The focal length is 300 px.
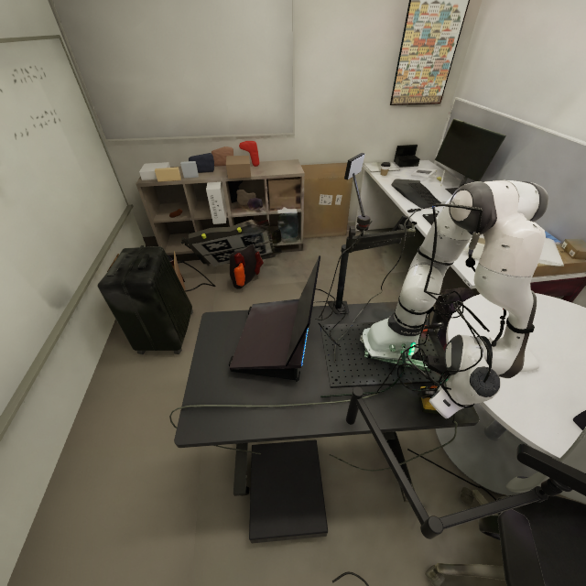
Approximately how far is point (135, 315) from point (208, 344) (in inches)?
38.36

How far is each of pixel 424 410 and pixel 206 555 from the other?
1.22 metres

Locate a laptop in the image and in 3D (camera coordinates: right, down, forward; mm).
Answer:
(278, 340), at (-55, 182, 1156)

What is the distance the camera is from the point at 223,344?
4.168 ft

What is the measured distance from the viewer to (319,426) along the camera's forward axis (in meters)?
1.01

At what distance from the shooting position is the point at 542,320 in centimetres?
143.1

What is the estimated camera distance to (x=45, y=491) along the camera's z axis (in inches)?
61.84

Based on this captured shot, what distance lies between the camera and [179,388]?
2005 mm

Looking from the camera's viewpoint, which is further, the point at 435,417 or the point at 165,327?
the point at 165,327

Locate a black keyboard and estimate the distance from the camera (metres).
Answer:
[416, 196], 2.417 metres

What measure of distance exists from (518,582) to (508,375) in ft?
2.02

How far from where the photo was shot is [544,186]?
1937mm

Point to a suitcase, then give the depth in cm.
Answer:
(157, 298), 190.1 cm

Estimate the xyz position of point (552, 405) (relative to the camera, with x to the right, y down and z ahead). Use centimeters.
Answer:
(97.1, 42.0, 111.9)

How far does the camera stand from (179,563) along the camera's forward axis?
135.5 cm

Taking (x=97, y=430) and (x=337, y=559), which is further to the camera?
(x=97, y=430)

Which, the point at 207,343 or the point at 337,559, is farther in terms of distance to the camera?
the point at 337,559

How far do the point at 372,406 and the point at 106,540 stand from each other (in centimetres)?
144.2

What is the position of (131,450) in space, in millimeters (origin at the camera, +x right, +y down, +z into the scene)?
(-929, 903, 1719)

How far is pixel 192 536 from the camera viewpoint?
1427 mm
